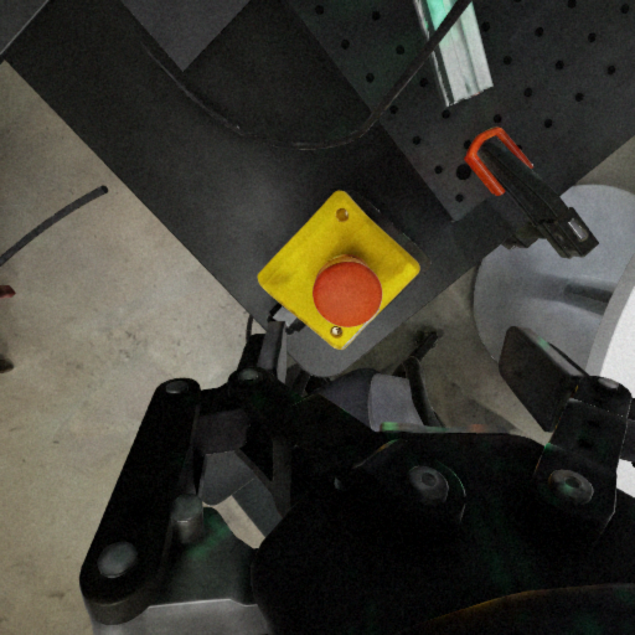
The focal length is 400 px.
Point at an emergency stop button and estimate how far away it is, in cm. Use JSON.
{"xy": [357, 299], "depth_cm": 21.1}
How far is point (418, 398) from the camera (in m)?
0.70
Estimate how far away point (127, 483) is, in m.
0.08
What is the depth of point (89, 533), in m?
1.31
